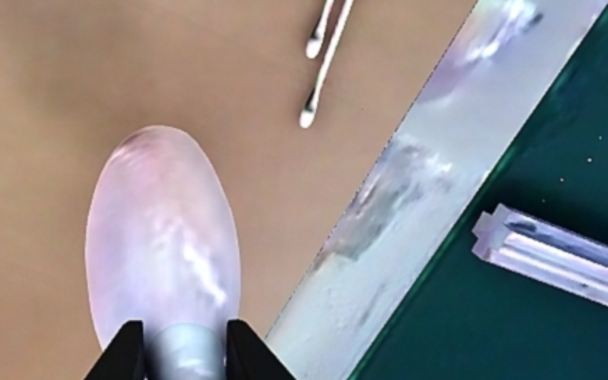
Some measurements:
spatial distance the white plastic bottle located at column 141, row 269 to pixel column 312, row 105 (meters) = 0.102
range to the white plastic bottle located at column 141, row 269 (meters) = 0.113
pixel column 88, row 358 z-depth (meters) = 0.225
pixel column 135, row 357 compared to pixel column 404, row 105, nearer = pixel column 135, row 357
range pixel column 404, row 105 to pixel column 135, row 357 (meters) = 0.147
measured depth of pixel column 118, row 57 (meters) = 0.177
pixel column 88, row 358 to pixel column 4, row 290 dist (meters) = 0.042
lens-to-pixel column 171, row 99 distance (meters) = 0.189
